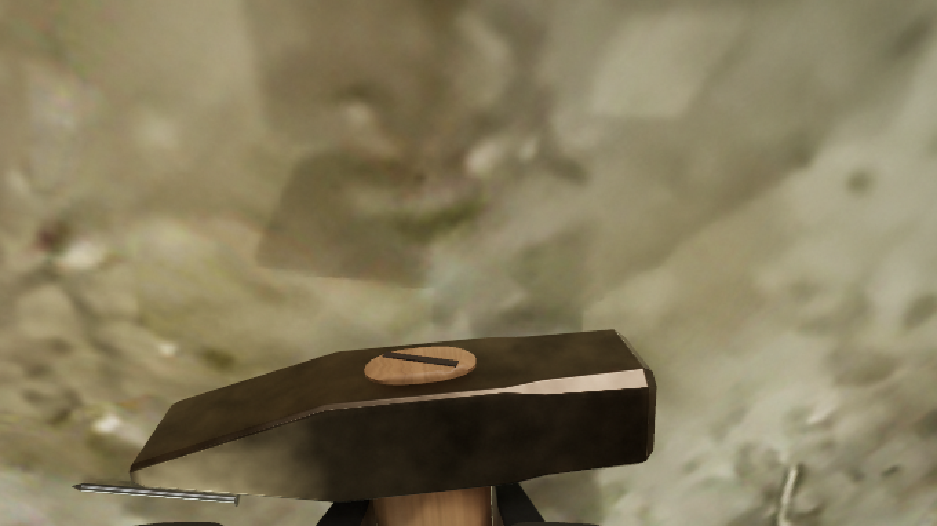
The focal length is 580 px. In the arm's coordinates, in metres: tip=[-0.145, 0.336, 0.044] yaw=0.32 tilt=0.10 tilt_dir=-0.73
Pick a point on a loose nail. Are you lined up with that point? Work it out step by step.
Loose nail: at (230, 497)
Spot straight below the gripper: (426, 402)
Offset right in the picture ≈ -0.061 m
Offset up in the picture ≈ -0.032 m
Picture right, in the arm's axes = (cos(yaw), sin(yaw)) = (cos(0.32), sin(0.32)) = (0.949, 0.315)
Picture up, in the arm's axes = (-sin(yaw), cos(yaw)) = (-0.315, 0.949)
Move = offset right · picture right + offset up · picture up = -0.061 · (0.949, 0.315) + (-0.032) · (-0.315, 0.949) = (-0.048, -0.050) m
Target = tip + move = (-0.145, 0.336) + (-0.048, -0.050) = (-0.193, 0.286) m
Length of the move = √((-0.048)² + (-0.050)²) = 0.069 m
Lined up (within 0.02 m)? 0.069 ≥ 0.02, so no
